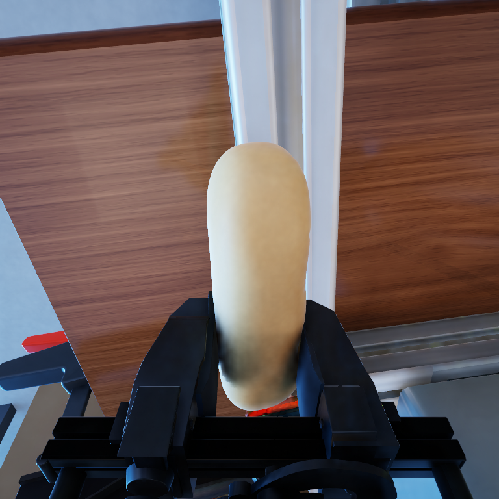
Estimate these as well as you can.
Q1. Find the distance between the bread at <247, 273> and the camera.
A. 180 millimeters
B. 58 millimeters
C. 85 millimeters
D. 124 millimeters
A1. C.

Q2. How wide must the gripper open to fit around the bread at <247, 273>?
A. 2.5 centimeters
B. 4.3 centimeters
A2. A.

